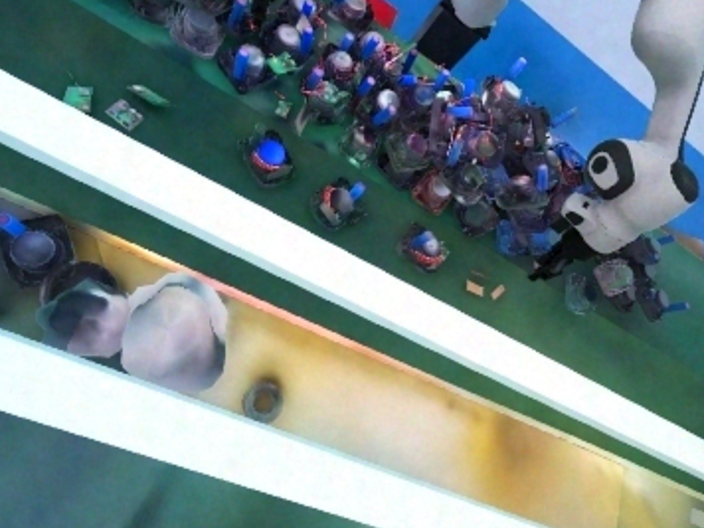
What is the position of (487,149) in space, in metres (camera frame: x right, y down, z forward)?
(0.302, -0.256, 0.881)

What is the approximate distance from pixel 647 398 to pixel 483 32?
3.843ft

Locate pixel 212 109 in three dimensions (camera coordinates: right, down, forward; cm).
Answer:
(-28.6, -31.4, 80.8)

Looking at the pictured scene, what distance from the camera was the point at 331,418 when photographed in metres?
0.78

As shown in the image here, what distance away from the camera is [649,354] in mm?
1188

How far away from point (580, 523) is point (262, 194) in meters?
1.09

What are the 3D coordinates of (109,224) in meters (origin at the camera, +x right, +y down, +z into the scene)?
(-0.427, -0.069, 0.699)

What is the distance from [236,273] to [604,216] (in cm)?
69.1

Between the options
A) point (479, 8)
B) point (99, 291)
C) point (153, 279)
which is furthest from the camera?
point (479, 8)

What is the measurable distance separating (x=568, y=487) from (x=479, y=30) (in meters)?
1.25

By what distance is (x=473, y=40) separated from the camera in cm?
116.8

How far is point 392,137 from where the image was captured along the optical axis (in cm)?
87.6

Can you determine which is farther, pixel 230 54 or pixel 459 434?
pixel 459 434

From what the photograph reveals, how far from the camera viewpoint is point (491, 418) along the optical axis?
92.4 cm

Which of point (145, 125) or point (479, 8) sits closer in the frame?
point (145, 125)

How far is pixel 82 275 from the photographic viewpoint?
2.162ft

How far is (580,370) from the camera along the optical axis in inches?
42.00

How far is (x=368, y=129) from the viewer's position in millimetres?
887

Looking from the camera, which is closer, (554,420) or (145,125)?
(145,125)

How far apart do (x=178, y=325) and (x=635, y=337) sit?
1272mm

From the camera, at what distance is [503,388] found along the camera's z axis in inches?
37.73

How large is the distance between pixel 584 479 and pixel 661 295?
0.55m

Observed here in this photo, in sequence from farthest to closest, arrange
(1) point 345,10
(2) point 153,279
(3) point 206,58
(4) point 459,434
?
(1) point 345,10 > (4) point 459,434 > (3) point 206,58 > (2) point 153,279
